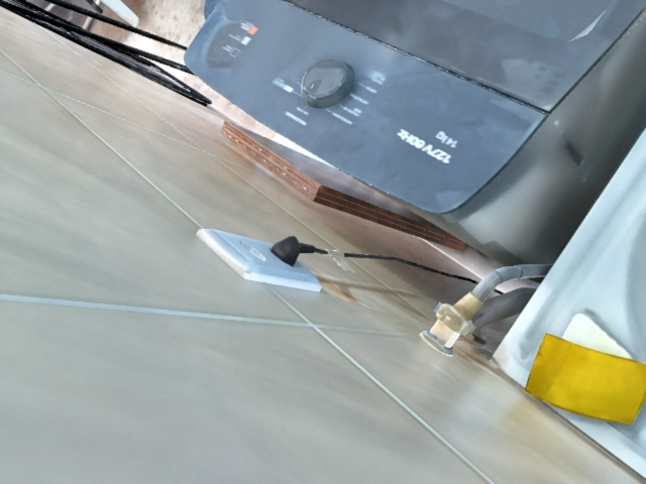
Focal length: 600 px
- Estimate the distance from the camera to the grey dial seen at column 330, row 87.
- Approx. 820 mm
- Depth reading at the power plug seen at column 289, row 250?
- Approx. 617 mm
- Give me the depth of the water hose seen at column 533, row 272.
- Approx. 725 mm
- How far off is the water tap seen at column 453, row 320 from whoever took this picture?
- Approx. 672 mm
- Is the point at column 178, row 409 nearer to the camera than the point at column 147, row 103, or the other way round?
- The point at column 178, row 409
